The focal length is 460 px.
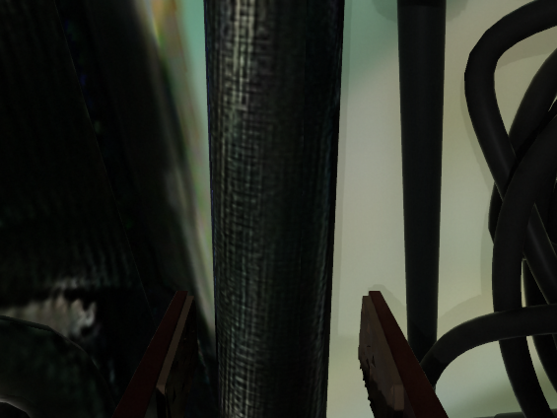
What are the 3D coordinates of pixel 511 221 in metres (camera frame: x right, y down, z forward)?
(0.052, 0.003, 0.103)

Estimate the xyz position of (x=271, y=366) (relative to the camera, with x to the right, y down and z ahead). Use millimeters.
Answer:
(-2, 45, 135)

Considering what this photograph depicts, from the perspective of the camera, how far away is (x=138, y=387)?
10.1 centimetres

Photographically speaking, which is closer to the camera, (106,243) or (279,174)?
(279,174)

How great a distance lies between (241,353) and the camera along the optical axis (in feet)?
0.447

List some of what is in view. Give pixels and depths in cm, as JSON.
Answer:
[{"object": "long black cylinder", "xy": [257, 244], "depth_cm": 12.0}, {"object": "black antenna", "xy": [424, 223], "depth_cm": 12.5}]

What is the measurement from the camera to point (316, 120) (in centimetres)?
11.0

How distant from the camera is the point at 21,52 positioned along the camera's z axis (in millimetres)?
125

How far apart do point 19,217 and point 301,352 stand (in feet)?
0.287

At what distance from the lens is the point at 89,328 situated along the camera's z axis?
0.150 m

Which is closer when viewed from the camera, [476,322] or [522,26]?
[522,26]

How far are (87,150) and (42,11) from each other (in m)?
0.043

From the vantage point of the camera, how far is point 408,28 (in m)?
0.105

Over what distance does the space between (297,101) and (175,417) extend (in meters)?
0.080

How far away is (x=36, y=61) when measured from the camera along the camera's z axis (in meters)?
0.129

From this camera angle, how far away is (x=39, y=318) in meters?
0.133

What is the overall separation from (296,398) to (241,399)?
0.017 metres
